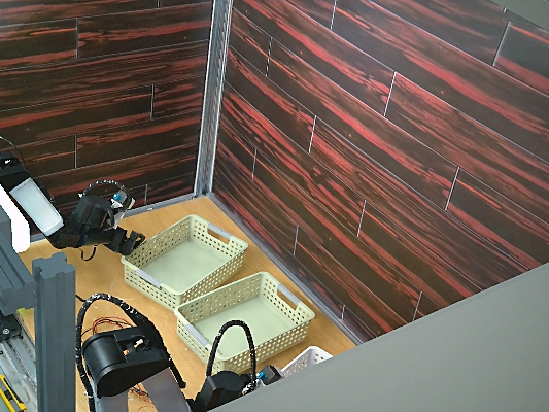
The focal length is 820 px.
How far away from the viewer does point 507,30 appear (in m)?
1.50

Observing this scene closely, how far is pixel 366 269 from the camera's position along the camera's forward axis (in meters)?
2.00

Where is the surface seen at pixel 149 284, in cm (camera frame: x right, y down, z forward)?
(-31.6, 20.0, 207.3)

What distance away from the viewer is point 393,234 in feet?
6.17

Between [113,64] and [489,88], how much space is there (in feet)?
3.43

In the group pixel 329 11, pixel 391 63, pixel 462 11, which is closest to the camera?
pixel 462 11

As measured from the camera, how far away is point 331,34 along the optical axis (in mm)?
1891

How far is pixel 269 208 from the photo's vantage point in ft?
7.58

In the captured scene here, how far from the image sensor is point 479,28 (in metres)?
1.54

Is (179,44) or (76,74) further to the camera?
(179,44)

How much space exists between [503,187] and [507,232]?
0.09 m

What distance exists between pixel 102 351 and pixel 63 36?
0.98 meters

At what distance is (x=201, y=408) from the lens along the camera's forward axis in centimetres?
155.6

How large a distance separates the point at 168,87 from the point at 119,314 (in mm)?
669

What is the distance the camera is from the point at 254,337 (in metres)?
2.04

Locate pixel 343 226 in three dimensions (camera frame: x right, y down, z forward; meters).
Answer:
(0.172, 0.050, 2.033)

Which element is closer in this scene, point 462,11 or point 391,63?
point 462,11
